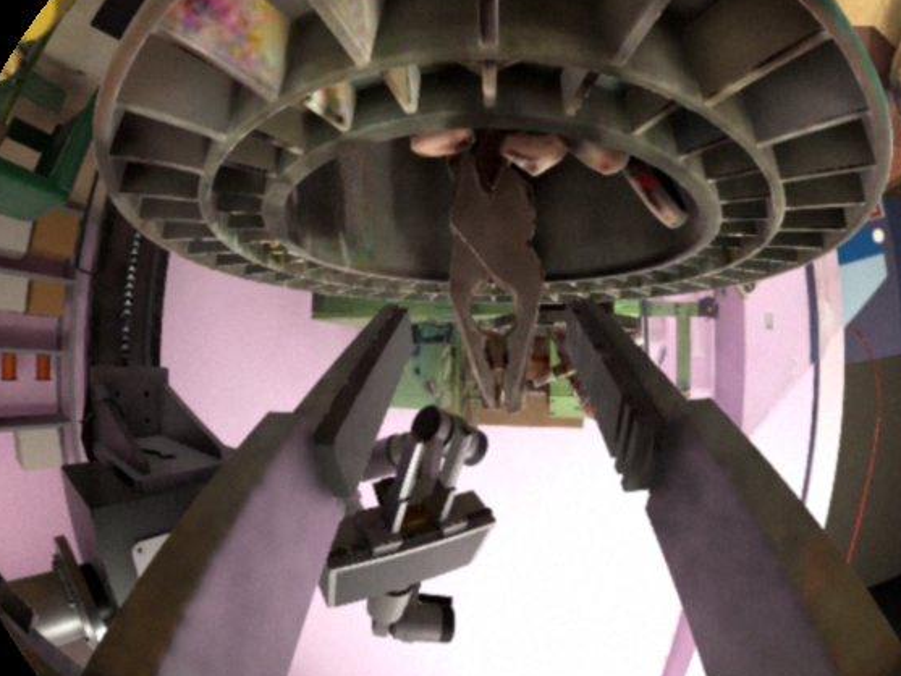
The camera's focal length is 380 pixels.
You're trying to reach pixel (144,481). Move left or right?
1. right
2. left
2
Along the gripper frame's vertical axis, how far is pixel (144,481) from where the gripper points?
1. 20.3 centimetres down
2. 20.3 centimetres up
1
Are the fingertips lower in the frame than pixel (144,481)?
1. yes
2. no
2
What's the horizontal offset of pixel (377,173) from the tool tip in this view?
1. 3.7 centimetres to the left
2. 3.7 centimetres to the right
1
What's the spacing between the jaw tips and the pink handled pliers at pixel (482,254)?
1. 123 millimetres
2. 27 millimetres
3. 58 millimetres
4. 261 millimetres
2
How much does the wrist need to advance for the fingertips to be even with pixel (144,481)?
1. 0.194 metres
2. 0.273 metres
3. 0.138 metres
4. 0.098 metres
4
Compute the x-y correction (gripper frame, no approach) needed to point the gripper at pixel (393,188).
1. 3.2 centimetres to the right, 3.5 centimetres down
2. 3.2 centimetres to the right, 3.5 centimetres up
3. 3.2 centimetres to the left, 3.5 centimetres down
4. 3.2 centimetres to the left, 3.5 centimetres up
4
